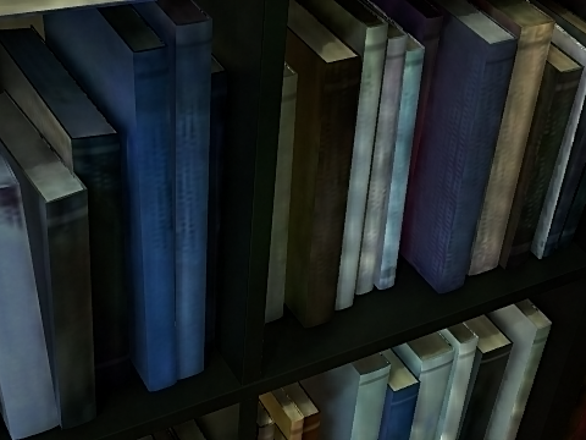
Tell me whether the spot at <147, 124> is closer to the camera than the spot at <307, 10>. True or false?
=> True.
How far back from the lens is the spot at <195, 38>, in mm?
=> Roughly 614 mm from the viewpoint.
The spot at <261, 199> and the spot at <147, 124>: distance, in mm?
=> roughly 93 mm
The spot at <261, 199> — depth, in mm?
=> Estimated at 672 mm.
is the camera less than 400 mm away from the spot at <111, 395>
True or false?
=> False.
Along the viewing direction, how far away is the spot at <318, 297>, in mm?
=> Roughly 813 mm.
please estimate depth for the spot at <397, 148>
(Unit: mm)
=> Depth: 781 mm.
